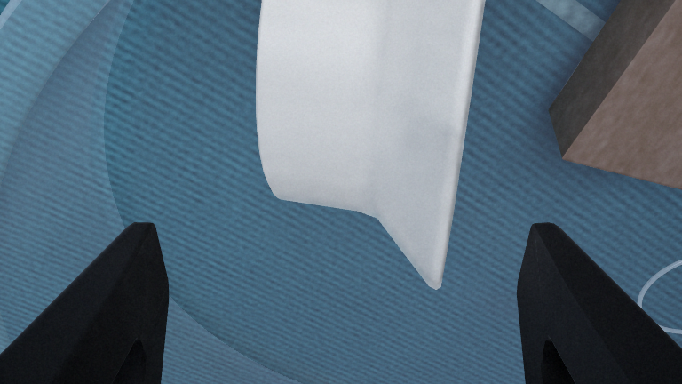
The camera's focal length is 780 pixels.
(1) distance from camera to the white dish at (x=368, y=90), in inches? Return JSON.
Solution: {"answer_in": 3.5}
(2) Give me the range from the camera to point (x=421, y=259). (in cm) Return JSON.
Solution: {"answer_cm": 9.7}
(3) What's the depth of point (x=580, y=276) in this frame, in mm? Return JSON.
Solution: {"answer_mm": 87}
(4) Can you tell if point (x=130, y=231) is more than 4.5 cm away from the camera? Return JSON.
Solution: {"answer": true}
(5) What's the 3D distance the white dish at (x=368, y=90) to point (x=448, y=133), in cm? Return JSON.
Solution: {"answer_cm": 1.2}
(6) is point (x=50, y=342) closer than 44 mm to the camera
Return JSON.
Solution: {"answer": false}
